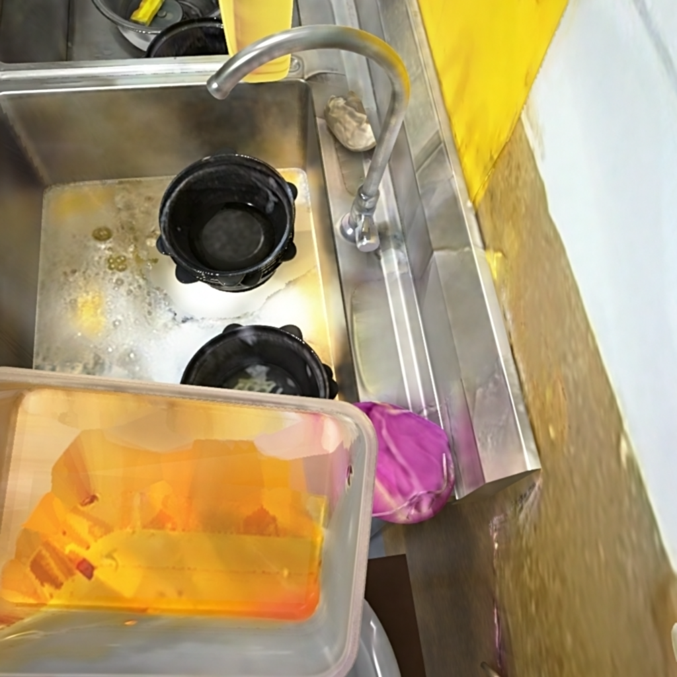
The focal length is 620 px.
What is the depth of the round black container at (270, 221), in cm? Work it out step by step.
True span ≈ 19.6 cm
Edges: (180, 261), (274, 167)
Span in pixels = √((274 - 180)² + (261 - 167)²) = 133 px
Distance = focal length × true span / span in pixels = 620 × 19.6 / 133 = 91.4 cm
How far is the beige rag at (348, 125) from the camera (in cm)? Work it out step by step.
True span ≈ 7.7 cm
Edges: (338, 95), (357, 151)
Span in pixels = √((357 - 338)² + (151 - 95)²) = 59 px
Distance = focal length × true span / span in pixels = 620 × 7.7 / 59 = 80.9 cm
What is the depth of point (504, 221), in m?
0.532
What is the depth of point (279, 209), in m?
0.941
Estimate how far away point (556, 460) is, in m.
0.476
